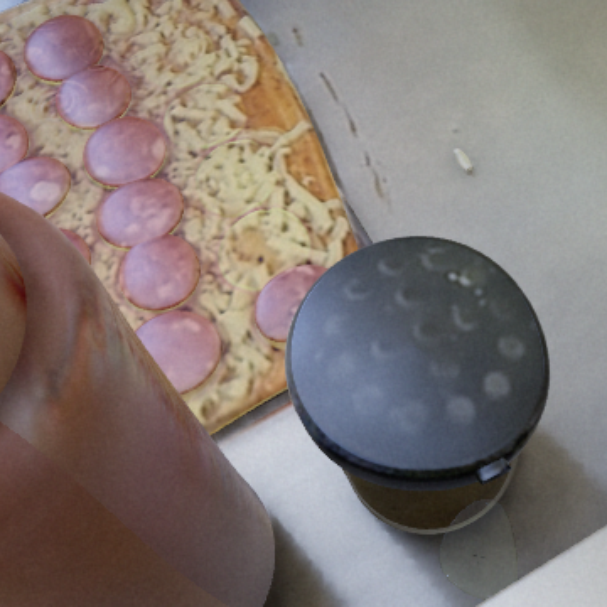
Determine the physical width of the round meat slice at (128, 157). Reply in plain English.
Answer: Best guess: 35 mm.
